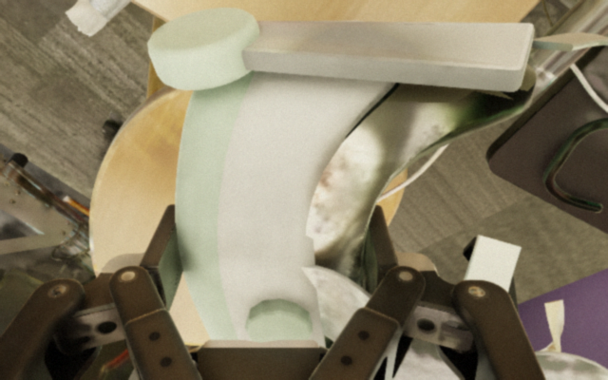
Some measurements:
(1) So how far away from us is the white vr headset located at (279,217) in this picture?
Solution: 15.4 cm
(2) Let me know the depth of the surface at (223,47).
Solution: 12.7 cm
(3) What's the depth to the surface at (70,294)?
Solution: 13.2 cm
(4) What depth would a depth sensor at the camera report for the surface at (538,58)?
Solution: 28.2 cm
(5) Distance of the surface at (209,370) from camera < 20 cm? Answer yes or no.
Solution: yes
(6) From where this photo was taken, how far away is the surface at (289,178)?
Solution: 14.8 cm
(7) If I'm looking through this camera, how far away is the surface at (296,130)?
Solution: 14.2 cm
